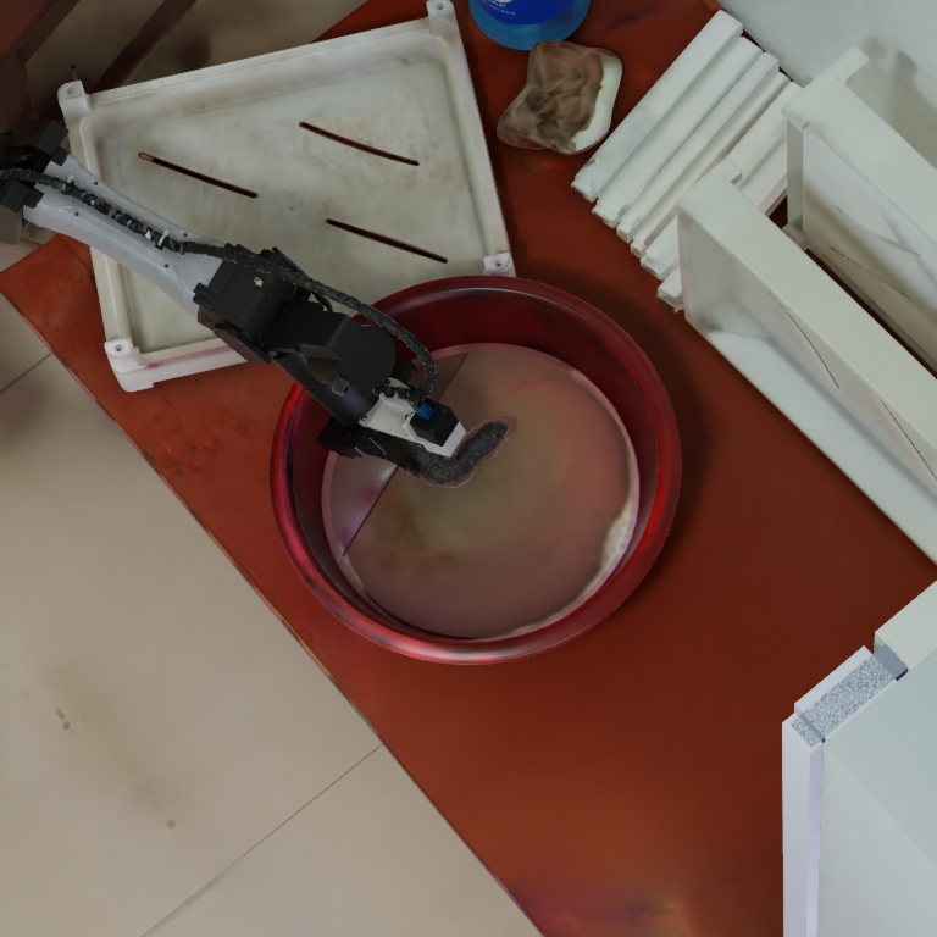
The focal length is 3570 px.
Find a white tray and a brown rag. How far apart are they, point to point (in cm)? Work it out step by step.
White tray: at (829, 380), depth ≈ 330.7 cm
Brown rag: at (564, 123), depth ≈ 343.7 cm
Difference in the image plane ≈ 34.8 cm
Depth difference = 343.7 - 330.7 = 13.0 cm
Distance = sqrt(difference in the image plane^2 + depth difference^2) = sqrt(34.8^2 + 13.0^2) = 37.1 cm
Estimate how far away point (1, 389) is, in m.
3.96
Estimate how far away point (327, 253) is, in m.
3.43
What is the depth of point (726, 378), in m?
3.37
